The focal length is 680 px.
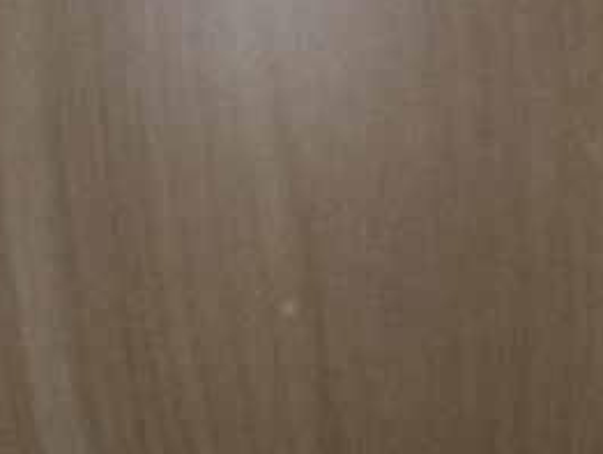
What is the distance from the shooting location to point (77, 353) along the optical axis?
0.15m

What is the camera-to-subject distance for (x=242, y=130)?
0.13 m

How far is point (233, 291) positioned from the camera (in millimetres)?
139

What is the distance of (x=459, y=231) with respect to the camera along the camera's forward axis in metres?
0.13

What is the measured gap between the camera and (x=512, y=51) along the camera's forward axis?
4.88 inches

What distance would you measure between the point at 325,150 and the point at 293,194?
1.1 cm

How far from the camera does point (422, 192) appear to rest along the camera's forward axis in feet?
0.43

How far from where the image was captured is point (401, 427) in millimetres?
137

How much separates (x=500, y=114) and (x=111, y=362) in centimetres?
9.8

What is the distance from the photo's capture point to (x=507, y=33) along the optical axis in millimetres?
124

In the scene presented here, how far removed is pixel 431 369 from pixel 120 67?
0.09 metres

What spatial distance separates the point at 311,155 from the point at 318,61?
0.061 ft

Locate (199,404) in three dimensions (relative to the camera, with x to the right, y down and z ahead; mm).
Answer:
(-23, 38, 143)

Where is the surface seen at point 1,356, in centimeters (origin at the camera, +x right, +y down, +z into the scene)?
(-7.3, 3.1, 15.0)

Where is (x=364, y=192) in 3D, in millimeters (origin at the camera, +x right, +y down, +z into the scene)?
(12, -7, 132)

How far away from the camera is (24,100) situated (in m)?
0.14

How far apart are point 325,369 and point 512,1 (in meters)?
0.08
